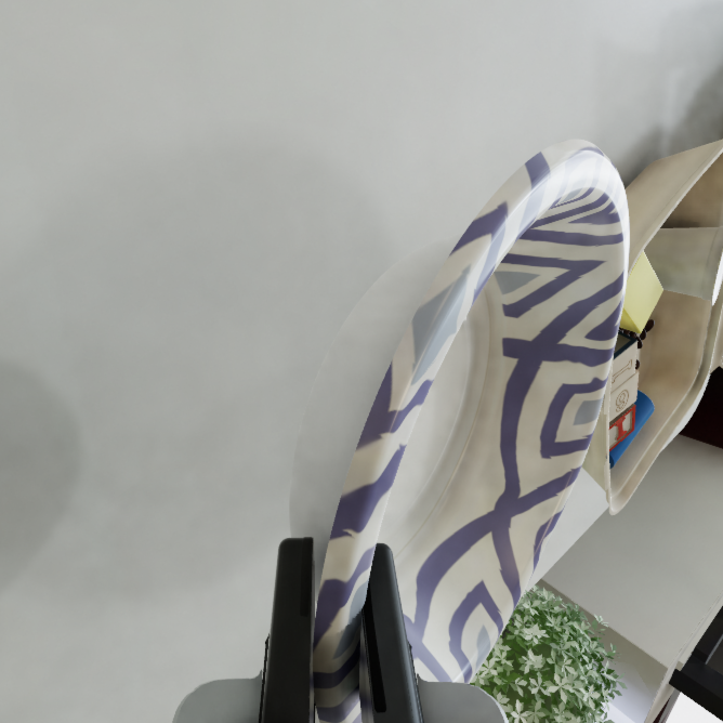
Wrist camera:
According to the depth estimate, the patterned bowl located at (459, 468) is 8.0 inches from the camera.
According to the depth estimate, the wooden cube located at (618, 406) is 15.1 inches from the camera.
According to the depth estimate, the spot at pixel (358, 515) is 3.4 inches from the camera.
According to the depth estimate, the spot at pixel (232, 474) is 8.5 inches from the camera.
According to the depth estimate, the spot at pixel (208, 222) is 6.7 inches from the camera.
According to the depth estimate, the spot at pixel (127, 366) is 6.7 inches from the camera.
